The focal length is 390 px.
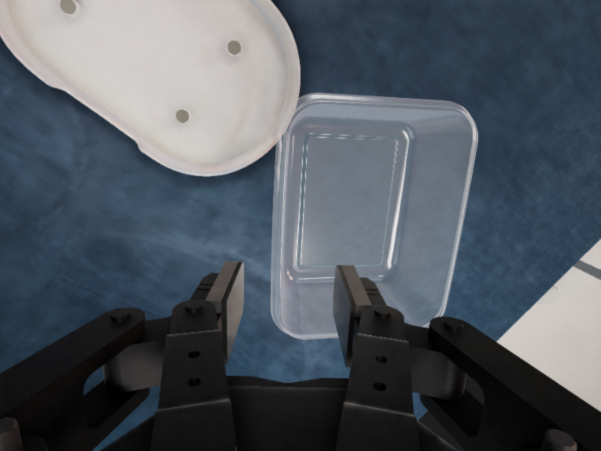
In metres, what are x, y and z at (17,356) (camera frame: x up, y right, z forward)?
(-0.088, -0.189, 0.262)

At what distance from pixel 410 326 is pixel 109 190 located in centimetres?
20.0

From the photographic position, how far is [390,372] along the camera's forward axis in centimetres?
7.9

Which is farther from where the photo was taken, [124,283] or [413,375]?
[124,283]

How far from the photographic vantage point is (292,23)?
0.749 feet

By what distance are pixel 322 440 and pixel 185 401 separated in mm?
25

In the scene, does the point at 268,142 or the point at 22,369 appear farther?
the point at 268,142

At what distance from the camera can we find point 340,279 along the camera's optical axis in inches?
5.56

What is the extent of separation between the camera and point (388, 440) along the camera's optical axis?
0.059 meters

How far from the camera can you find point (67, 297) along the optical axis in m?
0.255

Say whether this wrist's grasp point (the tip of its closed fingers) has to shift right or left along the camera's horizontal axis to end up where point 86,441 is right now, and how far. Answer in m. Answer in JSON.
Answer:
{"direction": "left", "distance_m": 0.045}

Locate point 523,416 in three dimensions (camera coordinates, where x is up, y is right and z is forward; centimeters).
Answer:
(-3.9, 4.6, 8.0)

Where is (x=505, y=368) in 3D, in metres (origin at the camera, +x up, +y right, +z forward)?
(-0.033, 0.047, 0.090)

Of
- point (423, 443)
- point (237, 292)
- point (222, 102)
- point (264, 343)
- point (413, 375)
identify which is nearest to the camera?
point (423, 443)

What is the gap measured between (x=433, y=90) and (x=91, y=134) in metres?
0.213

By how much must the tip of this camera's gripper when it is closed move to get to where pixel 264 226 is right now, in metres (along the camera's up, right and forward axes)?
(0.025, -0.020, 0.112)

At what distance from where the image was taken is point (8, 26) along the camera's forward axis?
7.71 inches

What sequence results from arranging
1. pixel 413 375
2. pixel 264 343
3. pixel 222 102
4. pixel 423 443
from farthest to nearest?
pixel 264 343, pixel 222 102, pixel 413 375, pixel 423 443

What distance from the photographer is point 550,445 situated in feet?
0.230

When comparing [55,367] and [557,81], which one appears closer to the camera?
[55,367]

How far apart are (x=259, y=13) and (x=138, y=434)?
0.719 feet

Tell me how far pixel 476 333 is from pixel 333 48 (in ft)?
0.629

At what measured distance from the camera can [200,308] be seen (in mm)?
110

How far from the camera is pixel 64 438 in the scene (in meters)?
0.084

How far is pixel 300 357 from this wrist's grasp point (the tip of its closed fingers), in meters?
0.169

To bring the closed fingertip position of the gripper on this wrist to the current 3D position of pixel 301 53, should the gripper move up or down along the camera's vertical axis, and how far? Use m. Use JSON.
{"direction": "up", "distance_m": 0.129}

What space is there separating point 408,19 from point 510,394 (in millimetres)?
226
